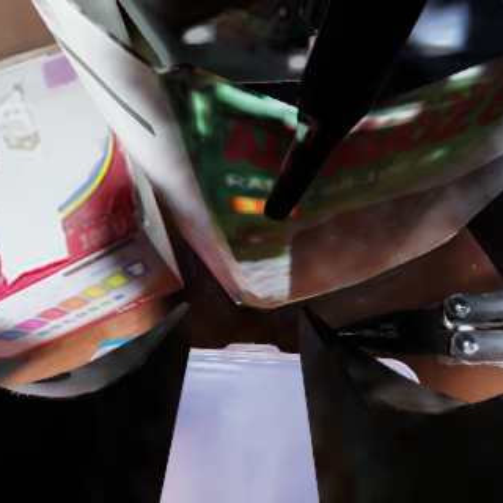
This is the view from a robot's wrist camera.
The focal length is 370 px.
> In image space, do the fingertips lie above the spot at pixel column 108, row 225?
No.
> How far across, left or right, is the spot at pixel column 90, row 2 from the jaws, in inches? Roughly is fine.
Around 2in left.
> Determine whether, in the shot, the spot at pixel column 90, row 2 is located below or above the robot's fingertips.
In the shot, the spot at pixel column 90, row 2 is above the robot's fingertips.
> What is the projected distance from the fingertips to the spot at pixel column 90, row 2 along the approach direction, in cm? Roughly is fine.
The spot at pixel column 90, row 2 is 4cm ahead.
